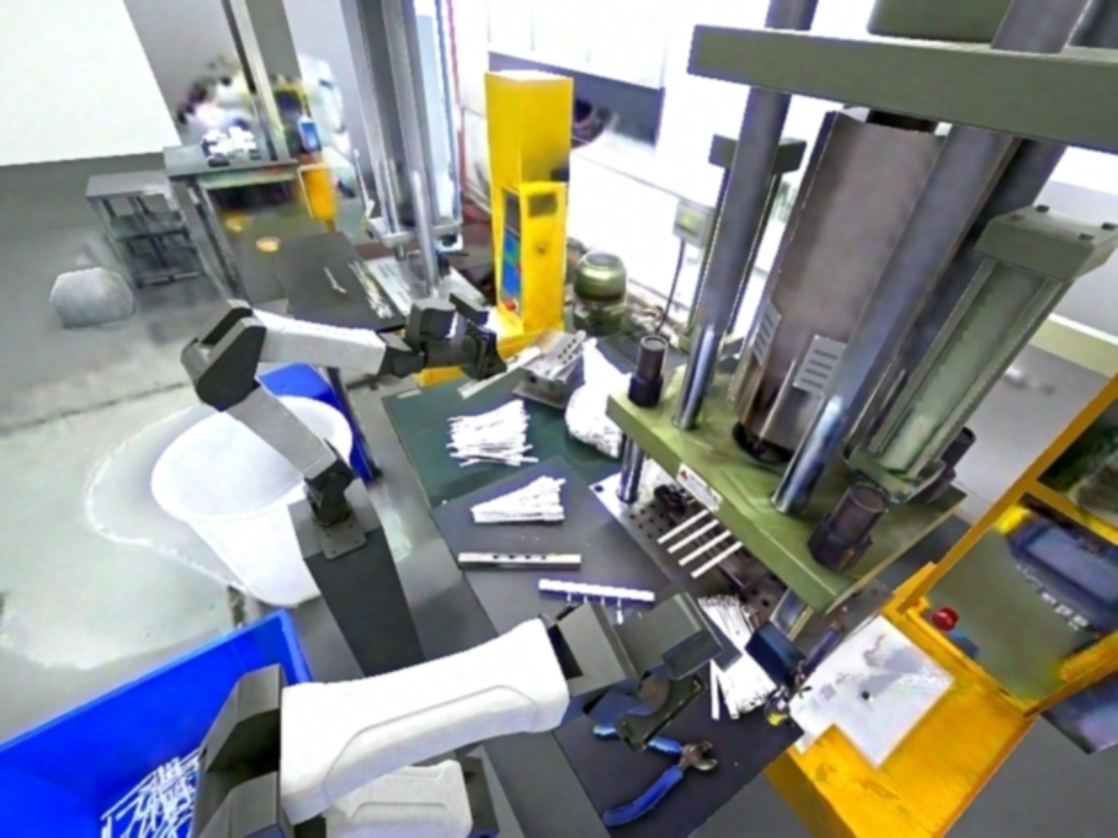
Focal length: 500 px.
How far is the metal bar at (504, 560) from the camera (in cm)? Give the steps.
True size ≈ 21.1 cm
Endpoints: (458, 560), (580, 560)
Size in pixels = 580 - 458 = 122 px
Distance = focal length * true size / size in pixels = 500 * 21.1 / 122 = 86.5 cm
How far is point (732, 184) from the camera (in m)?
0.563
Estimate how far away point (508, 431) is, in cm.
119.6
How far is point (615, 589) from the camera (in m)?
0.827
